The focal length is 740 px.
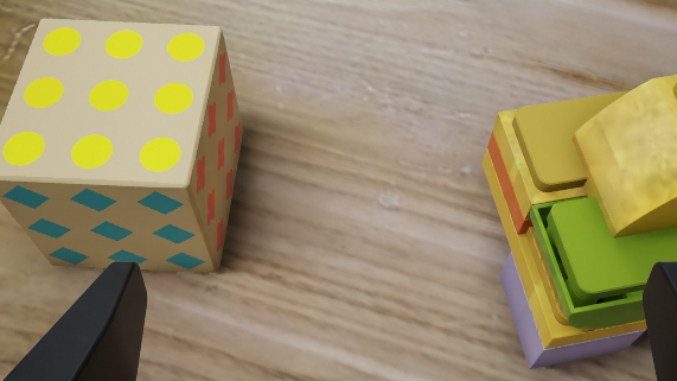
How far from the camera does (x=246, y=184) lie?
0.263 m

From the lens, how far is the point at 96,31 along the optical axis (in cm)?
22.4

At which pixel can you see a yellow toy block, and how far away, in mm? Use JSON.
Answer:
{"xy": [524, 144], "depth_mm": 209}

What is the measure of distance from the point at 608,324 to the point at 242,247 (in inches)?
4.65

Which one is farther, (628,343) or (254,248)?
(254,248)

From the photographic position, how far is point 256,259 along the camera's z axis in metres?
0.249

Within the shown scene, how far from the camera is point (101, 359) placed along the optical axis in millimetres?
111

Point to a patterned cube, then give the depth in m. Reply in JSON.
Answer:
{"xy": [75, 154], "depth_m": 0.202}

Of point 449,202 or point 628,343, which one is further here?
point 449,202

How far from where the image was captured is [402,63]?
29.1cm

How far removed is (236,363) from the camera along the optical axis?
232 mm

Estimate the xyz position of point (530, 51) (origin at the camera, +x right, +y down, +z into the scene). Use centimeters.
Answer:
(7.7, -5.6, 29.4)

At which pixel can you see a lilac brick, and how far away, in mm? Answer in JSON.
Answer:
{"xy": [615, 343], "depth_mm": 223}

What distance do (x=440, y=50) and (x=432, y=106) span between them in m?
0.028

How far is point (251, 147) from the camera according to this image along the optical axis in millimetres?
271

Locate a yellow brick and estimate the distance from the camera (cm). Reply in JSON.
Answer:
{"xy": [652, 178], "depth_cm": 18.3}

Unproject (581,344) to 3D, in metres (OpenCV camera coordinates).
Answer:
(0.071, 0.045, 0.217)

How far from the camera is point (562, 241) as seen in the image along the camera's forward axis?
0.193m

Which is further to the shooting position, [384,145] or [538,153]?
[384,145]

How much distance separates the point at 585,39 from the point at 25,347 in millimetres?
234

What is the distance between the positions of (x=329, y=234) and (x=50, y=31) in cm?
10.8

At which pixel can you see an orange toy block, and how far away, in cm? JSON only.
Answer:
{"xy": [492, 147], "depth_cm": 23.0}
